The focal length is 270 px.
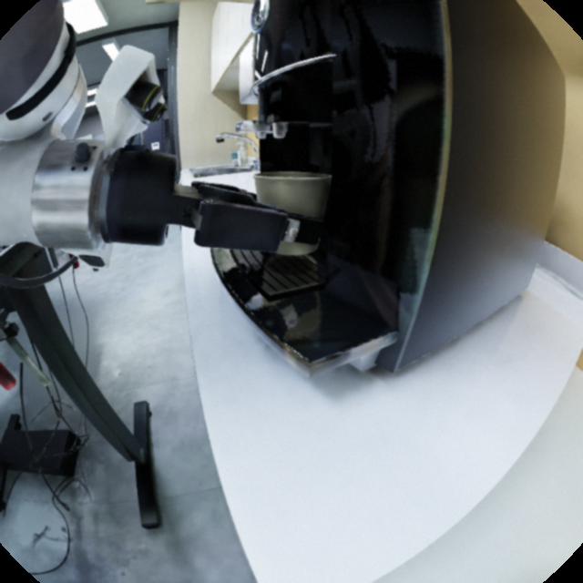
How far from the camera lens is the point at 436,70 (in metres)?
0.079

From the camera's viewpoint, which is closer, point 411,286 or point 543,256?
point 411,286

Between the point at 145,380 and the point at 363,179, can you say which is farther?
the point at 145,380

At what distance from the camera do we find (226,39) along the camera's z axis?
1.036 m

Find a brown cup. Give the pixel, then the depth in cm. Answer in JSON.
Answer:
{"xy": [304, 199], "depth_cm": 20.0}

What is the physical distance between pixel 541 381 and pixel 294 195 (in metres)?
0.276

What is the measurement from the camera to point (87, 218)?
0.132 metres

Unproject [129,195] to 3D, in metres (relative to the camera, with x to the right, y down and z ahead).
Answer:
(-0.106, -0.063, 0.143)

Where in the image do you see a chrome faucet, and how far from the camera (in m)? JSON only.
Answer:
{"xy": [219, 138], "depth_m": 1.384}

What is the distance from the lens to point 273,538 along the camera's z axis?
0.294ft

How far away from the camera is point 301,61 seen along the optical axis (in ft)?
0.404

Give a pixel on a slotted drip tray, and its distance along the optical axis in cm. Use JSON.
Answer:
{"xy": [264, 274], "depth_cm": 21.9}

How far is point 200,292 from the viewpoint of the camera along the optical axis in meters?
0.284

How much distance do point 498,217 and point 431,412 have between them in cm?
14.8

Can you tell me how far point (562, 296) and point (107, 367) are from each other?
180.9 cm

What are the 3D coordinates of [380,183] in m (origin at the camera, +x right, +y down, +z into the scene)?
(0.048, -0.058, 0.129)

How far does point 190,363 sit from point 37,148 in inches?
52.55

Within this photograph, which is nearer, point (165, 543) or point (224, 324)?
point (224, 324)

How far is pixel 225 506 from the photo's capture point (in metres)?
0.694

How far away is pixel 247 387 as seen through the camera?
17.6 cm
